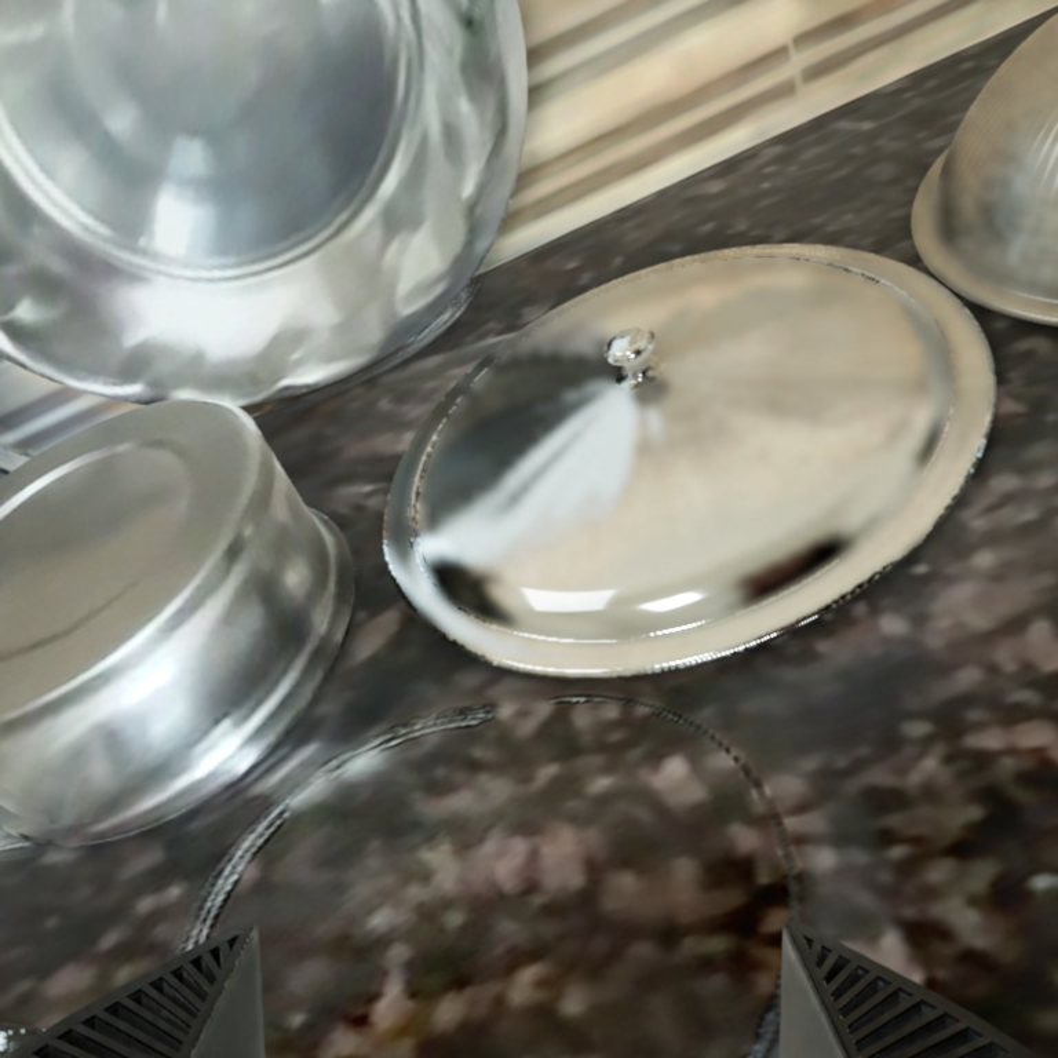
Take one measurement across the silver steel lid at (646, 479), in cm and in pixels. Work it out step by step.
Real span ≈ 21.4 cm
Edge pixels: (392, 581), (987, 343)
Span in the image = sqrt((987 - 392)^2 + (581 - 343)^2) = 641 px
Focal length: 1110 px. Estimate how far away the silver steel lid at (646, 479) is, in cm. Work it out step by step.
Distance from the camera = focal length * real span / span in the image = 1110 * 21.4 / 641 = 37.1 cm
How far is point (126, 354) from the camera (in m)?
0.501
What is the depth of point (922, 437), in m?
0.334
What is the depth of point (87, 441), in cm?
42.7
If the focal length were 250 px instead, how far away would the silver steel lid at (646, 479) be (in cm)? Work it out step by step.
Distance from the camera = focal length * real span / span in the image = 250 * 21.4 / 641 = 8.3 cm
